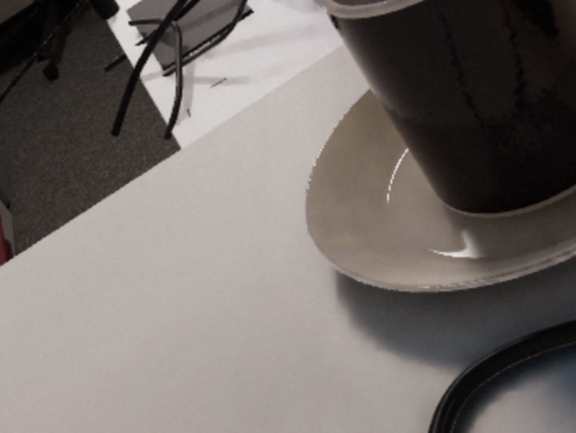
Question: How far does the camera sit from the spot at pixel 332,248?
Options: 0.76 m | 1.25 m | 0.47 m | 0.29 m
Answer: 0.47 m

Question: What depth does the camera see the spot at pixel 482,357 at?
Options: 0.08 m | 0.86 m | 0.18 m | 0.40 m
Answer: 0.40 m

Question: The spot at pixel 296,135 closer than 1 m to the lens?
Options: No | Yes
Answer: Yes

Question: Figure out whether the spot at pixel 511,300 or the spot at pixel 405,158 is nearer the camera.
Options: the spot at pixel 405,158 | the spot at pixel 511,300
Answer: the spot at pixel 511,300

Question: How far is the spot at pixel 90,282 from where the picture was taken?
Options: 0.58 m | 1.96 m | 1.07 m
Answer: 0.58 m

Question: how far away is the spot at pixel 379,300 from the camera in this shot
Options: 1.29 m | 0.46 m | 0.77 m
Answer: 0.46 m

Question: How far apart are the spot at pixel 482,357 and the spot at pixel 379,300 in real space, point to point?
Options: 0.01 m | 0.15 m | 0.07 m | 0.03 m
Answer: 0.07 m

